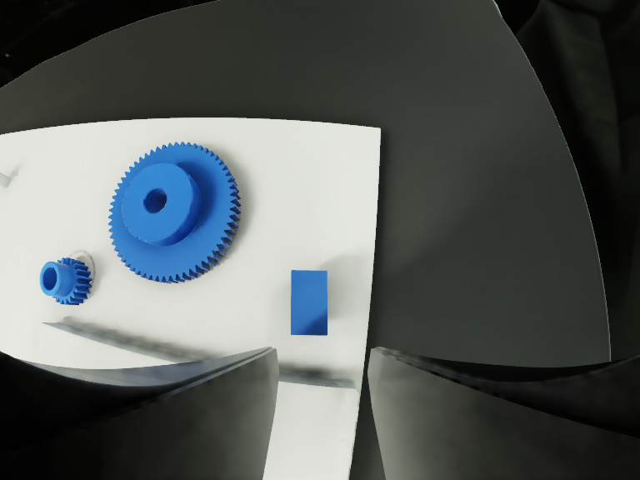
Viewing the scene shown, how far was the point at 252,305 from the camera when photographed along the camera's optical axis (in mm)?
131

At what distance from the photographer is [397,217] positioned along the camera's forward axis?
0.145 meters

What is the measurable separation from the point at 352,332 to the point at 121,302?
104 mm

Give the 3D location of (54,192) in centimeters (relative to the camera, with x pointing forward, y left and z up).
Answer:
(14.3, 14.9, 2.6)

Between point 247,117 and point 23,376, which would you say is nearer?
point 23,376

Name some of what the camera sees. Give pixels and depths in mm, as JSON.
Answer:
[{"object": "small blue gear", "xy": [72, 280], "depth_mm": 121}]

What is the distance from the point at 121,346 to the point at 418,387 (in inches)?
4.87

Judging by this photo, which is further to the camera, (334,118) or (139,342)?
(334,118)

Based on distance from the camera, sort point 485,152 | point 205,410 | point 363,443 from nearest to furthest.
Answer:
point 205,410
point 363,443
point 485,152

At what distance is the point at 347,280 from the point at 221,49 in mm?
147

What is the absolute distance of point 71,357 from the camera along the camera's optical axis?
0.369 feet

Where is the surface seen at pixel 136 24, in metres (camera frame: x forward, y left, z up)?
(0.173, 0.129, 0.151)

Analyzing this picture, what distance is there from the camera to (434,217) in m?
0.145

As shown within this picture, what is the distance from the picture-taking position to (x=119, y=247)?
12.6cm

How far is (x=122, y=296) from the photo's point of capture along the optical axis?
132 millimetres

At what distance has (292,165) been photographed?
0.143 metres

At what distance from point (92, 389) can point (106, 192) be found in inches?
6.24

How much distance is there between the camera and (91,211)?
5.52 inches
